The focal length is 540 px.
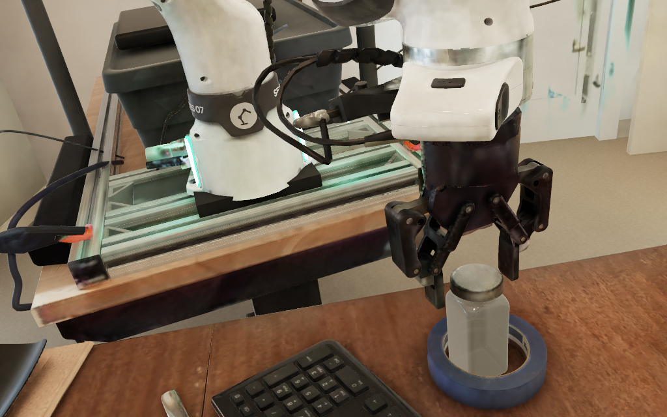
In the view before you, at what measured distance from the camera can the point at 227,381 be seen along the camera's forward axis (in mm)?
547

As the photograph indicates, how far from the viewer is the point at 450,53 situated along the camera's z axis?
34.2 centimetres

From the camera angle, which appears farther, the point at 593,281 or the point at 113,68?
the point at 113,68

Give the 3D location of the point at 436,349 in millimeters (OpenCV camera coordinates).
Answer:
(98, 134, 514)

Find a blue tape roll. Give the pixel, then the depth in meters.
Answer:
(456, 378), 0.480 meters

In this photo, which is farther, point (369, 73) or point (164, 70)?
point (369, 73)

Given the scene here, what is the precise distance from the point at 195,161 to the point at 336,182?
19.3 cm

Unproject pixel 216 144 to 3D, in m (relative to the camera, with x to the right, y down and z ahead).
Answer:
(-0.150, -0.081, 0.691)

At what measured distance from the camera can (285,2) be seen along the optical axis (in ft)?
3.950

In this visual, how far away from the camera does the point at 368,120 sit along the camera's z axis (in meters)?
0.934

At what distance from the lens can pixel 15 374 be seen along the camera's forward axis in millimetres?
565

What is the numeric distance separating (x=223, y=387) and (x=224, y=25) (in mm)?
396

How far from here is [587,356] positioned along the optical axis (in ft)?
1.686

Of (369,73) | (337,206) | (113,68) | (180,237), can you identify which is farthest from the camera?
(369,73)

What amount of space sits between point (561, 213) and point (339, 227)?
1628mm

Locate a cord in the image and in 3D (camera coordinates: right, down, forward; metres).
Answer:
(63, 182), at (-0.395, -0.039, 0.789)

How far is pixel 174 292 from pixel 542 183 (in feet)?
1.581

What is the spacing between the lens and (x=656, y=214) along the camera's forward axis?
6.609 ft

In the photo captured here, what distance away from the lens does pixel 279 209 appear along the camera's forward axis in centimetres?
71.2

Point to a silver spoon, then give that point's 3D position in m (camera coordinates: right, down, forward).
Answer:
(173, 408), at (-0.154, 0.192, 0.518)
